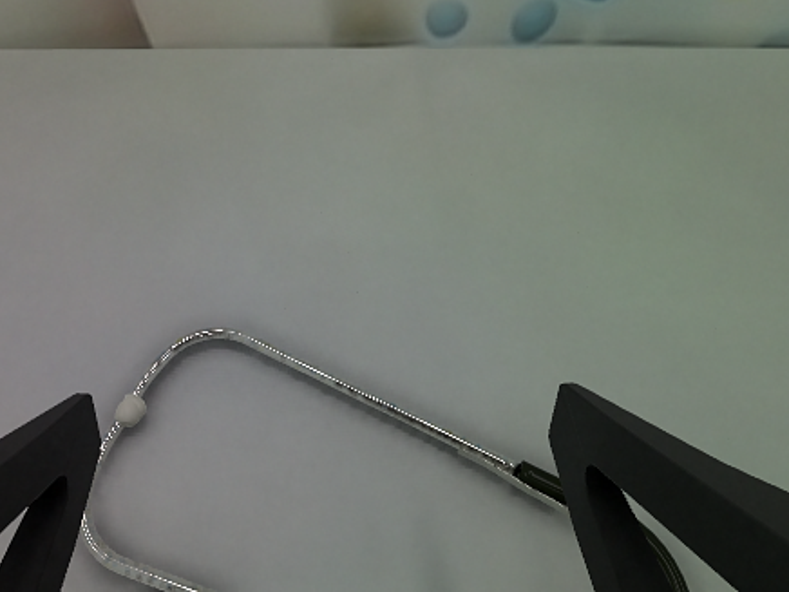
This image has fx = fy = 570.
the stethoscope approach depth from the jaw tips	2.8 in.
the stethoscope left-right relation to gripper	Left.
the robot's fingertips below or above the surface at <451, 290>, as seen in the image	Below.
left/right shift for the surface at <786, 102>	Right 10.8 in.
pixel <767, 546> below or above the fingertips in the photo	Below.
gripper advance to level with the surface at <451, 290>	5.0 in.
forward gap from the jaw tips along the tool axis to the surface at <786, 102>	9.9 in.
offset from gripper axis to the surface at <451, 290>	Right 2.2 in and down 1.9 in.
